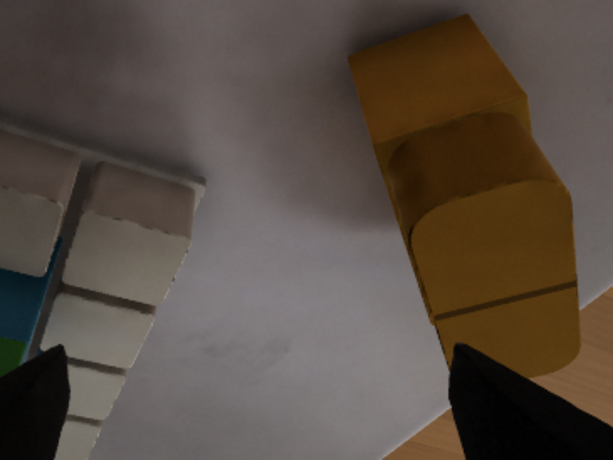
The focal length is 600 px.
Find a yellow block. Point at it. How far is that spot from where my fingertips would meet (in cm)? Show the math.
Where the fingertips would meet: pixel (263, 383), depth: about 9.5 cm
Yellow block: pixel (518, 222), depth: about 10.2 cm
Ahead = object depth - fingertip depth = 10.2 - 9.5 = 0.7 cm
Right of the fingertips: about 4.4 cm
Down from the fingertips: about -2.5 cm
Straight-line distance = sqrt(ahead^2 + right^2 + down^2) = sqrt(0.7^2 + 4.4^2 + (-2.5)^2) = 5.1 cm
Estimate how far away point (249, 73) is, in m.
0.15
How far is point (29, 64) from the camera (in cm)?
14.4
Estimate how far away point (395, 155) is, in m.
0.12
